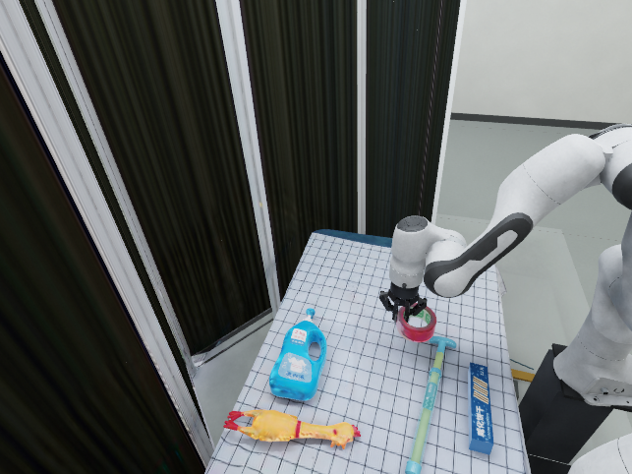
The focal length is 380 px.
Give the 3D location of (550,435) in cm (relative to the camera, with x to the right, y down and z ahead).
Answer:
(72.0, 59.9, 115.0)

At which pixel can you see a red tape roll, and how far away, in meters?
(408, 333), 1.055 meters

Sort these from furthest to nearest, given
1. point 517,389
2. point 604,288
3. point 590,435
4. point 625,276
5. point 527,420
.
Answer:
point 517,389 → point 527,420 → point 590,435 → point 604,288 → point 625,276

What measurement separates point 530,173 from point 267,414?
0.802m

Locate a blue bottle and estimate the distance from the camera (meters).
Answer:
(292, 360), 1.060 meters

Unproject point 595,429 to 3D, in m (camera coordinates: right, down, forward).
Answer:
(0.801, 0.545, 1.075)

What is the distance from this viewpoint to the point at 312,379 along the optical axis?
101.5cm

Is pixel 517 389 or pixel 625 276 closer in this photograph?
pixel 625 276

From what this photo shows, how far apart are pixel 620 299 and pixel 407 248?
46.5 centimetres

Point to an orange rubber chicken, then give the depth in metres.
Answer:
[262,419], 0.937 metres

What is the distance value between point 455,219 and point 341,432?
7.391ft

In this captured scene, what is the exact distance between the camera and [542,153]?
0.729m

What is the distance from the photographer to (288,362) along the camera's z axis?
1056mm

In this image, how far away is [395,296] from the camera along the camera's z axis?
1.041m

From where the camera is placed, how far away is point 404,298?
3.281ft

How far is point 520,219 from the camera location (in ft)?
2.409

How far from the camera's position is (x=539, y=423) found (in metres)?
1.133

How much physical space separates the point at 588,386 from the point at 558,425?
208 mm

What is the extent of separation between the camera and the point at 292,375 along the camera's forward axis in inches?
40.32

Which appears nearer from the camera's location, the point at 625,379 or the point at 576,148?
the point at 576,148

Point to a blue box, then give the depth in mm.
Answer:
(479, 439), 886 mm
